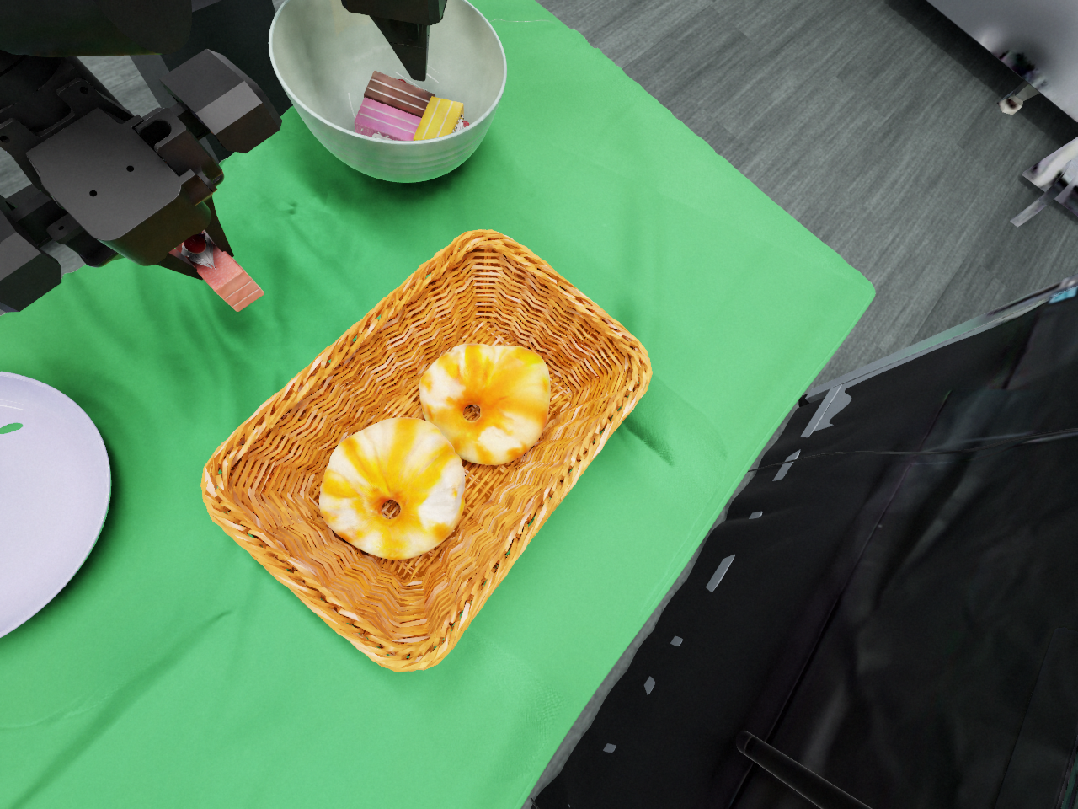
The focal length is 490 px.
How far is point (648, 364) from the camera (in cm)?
39.7
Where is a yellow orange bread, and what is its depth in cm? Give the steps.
Location: (427, 519)
Edges: (373, 554), (418, 418)
Apparent size = √((418 − 373)² + (554 − 418)²) = 143 px
True size ≈ 10.7 cm
Distance = focal length × true size ÷ apparent size = 490 × 10.7 ÷ 143 = 36.7 cm
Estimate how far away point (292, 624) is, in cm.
37.4
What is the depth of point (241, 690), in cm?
35.6
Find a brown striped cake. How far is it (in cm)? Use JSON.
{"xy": [376, 90], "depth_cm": 48.7}
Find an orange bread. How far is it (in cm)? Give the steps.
Location: (504, 419)
Edges: (421, 404), (548, 404)
Apparent size = 548 − 421 = 127 px
True size ≈ 10.6 cm
Distance = focal length × true size ÷ apparent size = 490 × 10.6 ÷ 127 = 40.9 cm
